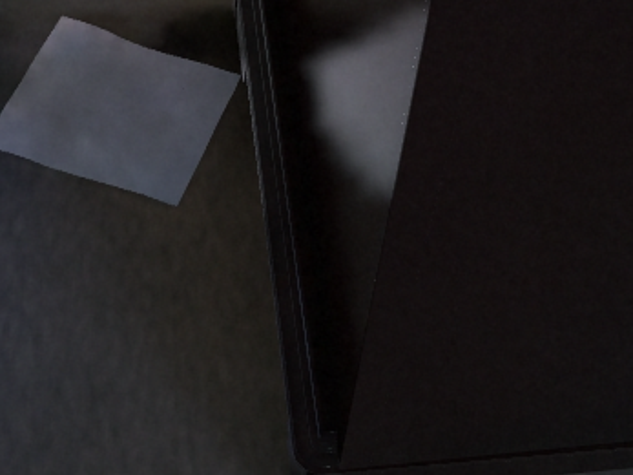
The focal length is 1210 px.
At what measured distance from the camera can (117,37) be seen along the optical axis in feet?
3.420

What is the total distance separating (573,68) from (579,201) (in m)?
0.090

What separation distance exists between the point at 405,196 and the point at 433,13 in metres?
0.107

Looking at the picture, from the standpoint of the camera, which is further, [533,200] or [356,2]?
[356,2]

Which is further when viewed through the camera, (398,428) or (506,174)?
(398,428)

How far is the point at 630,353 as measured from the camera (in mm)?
643

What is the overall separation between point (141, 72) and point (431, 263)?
1.776 ft

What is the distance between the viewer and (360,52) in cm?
54.7

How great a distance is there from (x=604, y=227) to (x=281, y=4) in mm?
395

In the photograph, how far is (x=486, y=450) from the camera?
727mm

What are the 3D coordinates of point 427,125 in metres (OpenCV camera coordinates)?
(0.042, -0.043, 0.457)

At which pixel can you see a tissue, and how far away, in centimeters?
(121, 92), 100.5 centimeters

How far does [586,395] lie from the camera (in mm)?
680

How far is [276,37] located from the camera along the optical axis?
884mm

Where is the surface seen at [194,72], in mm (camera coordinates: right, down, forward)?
(-104, -141, 1025)

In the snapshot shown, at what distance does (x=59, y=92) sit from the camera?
39.39 inches

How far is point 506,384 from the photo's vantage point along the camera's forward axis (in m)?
0.655
